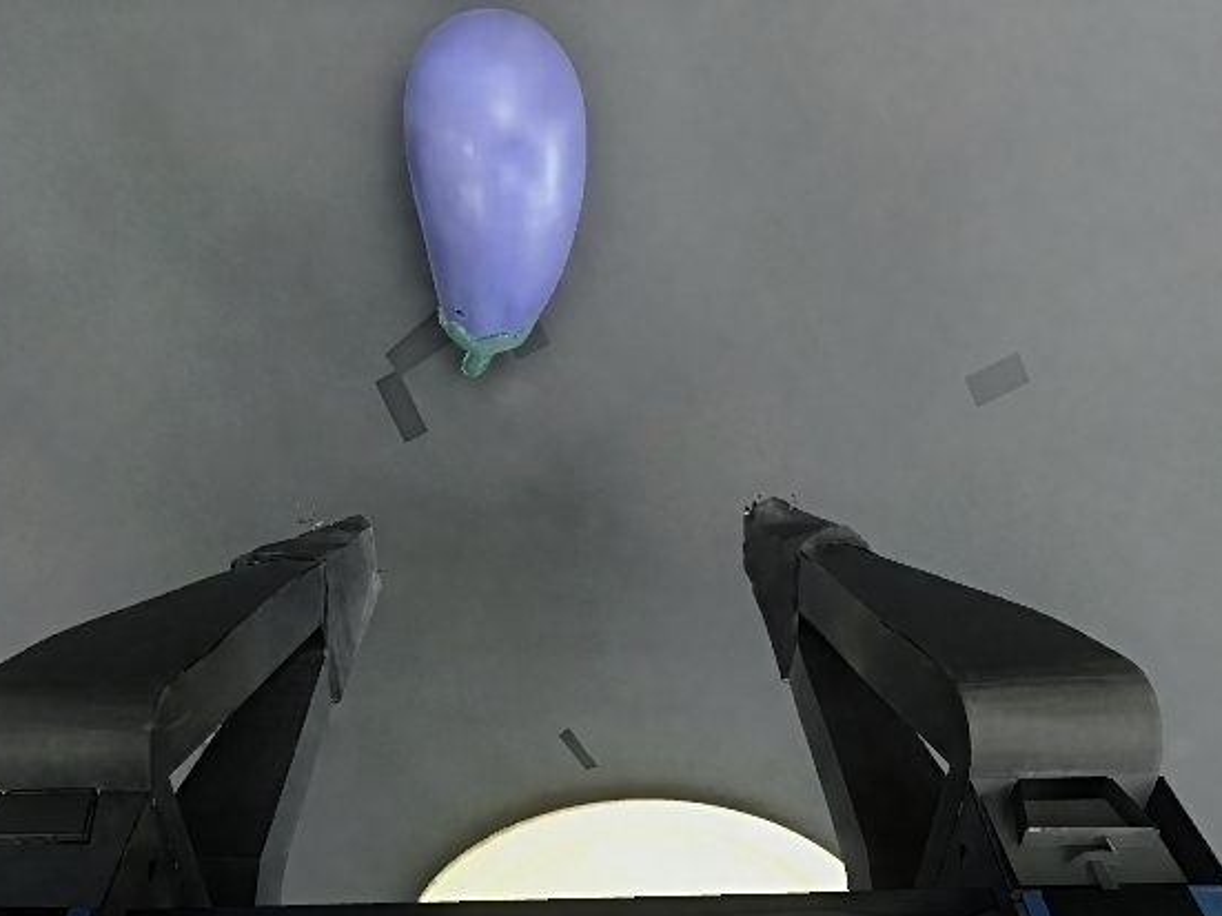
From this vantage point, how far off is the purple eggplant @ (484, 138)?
19.6 cm

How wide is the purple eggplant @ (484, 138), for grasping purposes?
3.6 cm

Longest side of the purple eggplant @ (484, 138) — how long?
7.0 cm

